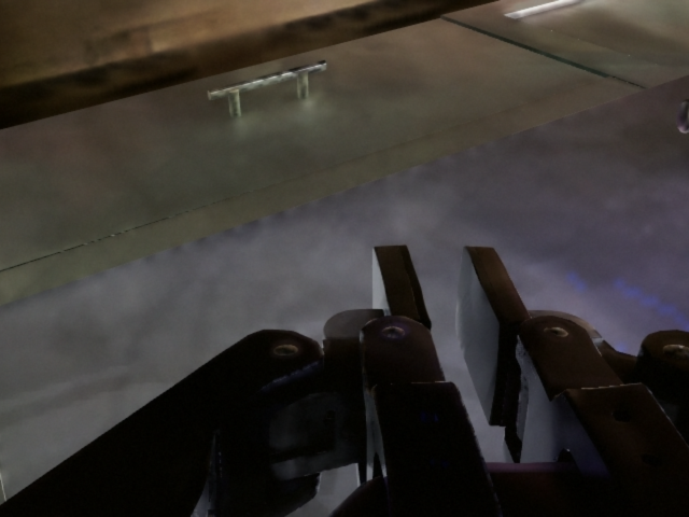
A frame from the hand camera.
Looking through the camera, the drawer at pixel (x=250, y=119) is about 757 millimeters away.
The distance between the lens and the point at (x=491, y=21) is 965 millimeters.
From the lens, the point at (x=364, y=126) is about 720 millimeters away.
Measured in 3D, the distance from the point at (x=19, y=367) to the drawer at pixel (x=250, y=119) is 560 millimeters.
Between the point at (x=461, y=385) and the point at (x=669, y=403), the lens is nearest to the point at (x=669, y=403).
From the viewpoint of this photo, the point at (x=567, y=144) is 318 millimeters away.
The depth of the point at (x=235, y=339) is 227 millimeters.
